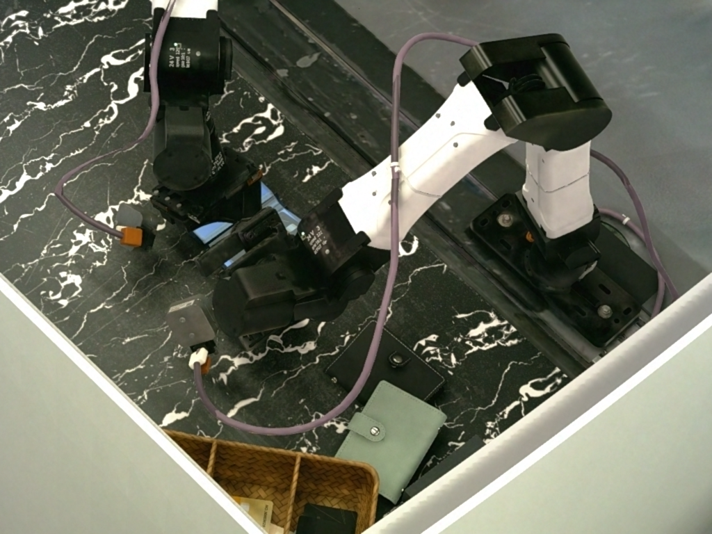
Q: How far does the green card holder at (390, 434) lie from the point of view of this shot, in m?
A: 2.1
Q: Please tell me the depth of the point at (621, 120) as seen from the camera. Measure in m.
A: 2.4
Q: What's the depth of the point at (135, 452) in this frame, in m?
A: 1.1
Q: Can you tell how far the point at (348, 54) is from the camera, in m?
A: 2.4
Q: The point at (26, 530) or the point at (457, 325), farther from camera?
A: point at (457, 325)
